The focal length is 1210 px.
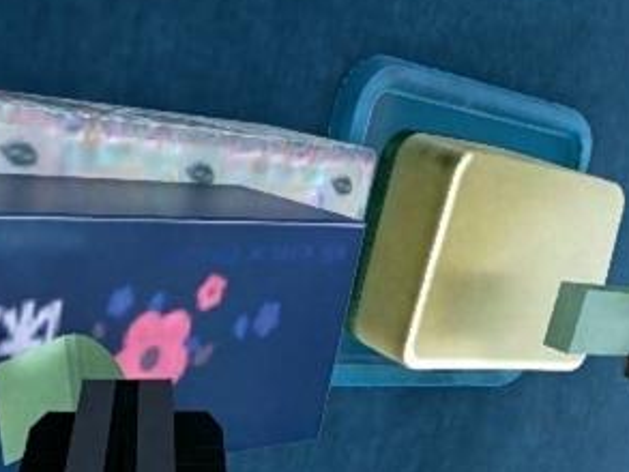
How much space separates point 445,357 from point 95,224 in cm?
20.1

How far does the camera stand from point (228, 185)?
0.297 metres

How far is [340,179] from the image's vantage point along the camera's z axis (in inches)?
13.05

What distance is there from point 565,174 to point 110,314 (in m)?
0.228

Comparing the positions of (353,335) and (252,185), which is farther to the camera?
(353,335)

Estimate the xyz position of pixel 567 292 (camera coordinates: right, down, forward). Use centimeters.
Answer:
(7.2, 1.7, 35.9)

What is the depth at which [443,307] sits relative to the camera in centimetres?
38.9

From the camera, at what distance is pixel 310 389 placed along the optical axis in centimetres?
27.6

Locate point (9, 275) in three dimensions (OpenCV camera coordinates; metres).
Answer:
(-0.053, 0.007, 0.207)

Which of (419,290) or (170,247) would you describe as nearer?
(170,247)

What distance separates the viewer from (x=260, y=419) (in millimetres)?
266

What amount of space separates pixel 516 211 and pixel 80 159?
179 millimetres

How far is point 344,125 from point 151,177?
114 millimetres

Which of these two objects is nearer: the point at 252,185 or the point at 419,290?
the point at 252,185

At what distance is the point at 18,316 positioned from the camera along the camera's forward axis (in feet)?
0.692

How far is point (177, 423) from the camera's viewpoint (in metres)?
0.173

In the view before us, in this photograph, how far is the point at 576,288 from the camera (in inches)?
14.07
